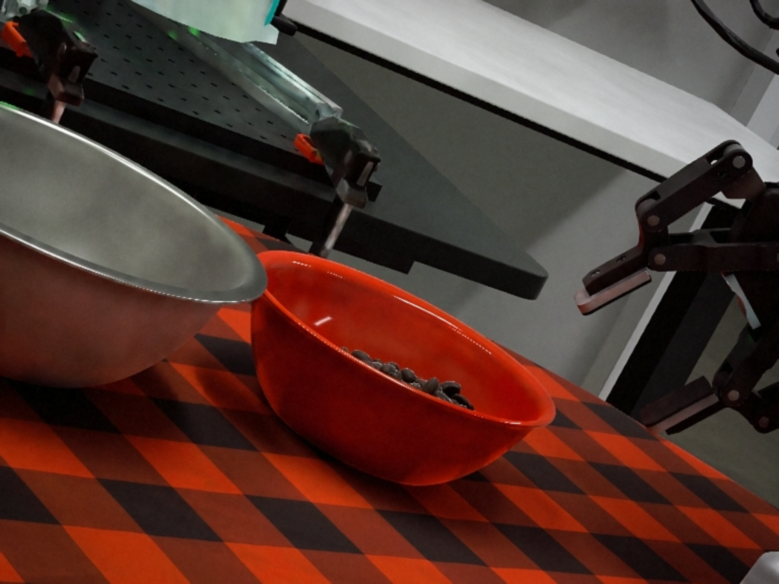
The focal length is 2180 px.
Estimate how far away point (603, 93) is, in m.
2.876
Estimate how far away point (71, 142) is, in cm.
101.0
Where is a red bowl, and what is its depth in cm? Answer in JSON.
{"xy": [406, 335], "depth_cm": 110.9}
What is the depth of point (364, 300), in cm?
110.6
